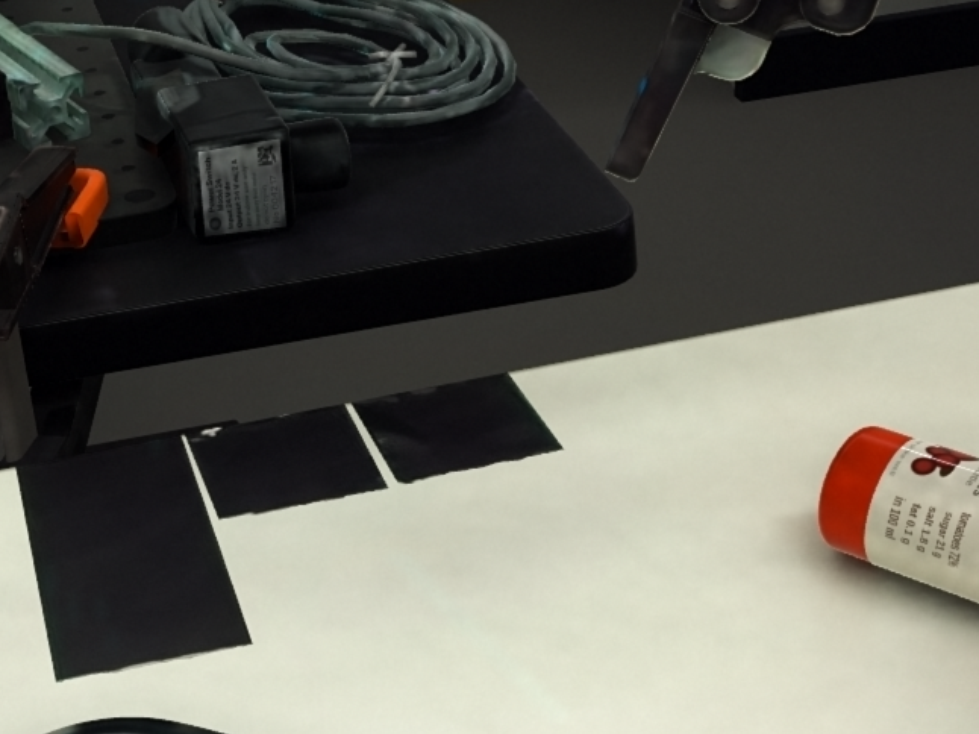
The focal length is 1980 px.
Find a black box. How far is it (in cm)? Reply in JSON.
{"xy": [191, 108], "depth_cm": 69.3}
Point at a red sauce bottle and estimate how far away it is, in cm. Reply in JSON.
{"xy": [914, 487], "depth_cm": 48.2}
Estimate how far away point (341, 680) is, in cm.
48.0
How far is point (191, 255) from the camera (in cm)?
68.2
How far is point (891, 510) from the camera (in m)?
0.48
